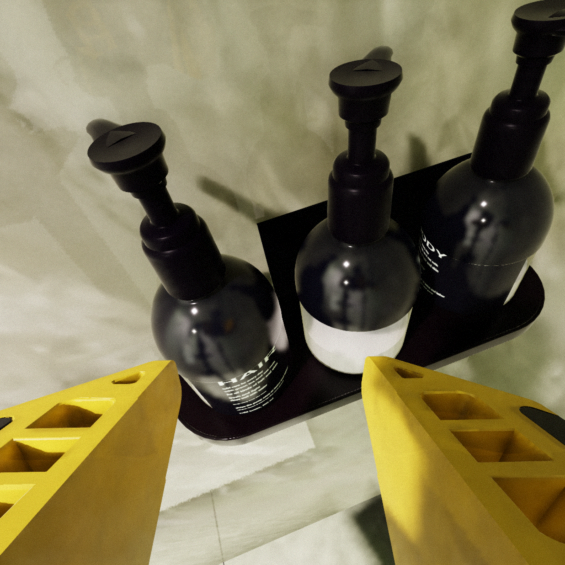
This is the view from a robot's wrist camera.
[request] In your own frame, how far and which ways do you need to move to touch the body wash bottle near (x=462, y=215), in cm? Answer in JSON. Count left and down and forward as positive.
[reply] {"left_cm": -10.1, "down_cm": -0.3, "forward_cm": 10.9}
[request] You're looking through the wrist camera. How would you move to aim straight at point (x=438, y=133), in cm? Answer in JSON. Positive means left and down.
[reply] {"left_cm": -10.0, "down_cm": -3.6}
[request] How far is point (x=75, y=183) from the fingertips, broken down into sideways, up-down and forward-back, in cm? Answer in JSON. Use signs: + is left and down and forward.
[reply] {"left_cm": 9.3, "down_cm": -2.4, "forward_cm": 9.9}
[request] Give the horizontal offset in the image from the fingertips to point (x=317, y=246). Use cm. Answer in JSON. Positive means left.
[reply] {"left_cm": -2.2}
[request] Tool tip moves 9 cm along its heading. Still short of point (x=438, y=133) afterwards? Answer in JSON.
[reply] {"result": true}
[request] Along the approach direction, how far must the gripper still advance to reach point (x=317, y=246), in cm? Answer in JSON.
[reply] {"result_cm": 8.8}
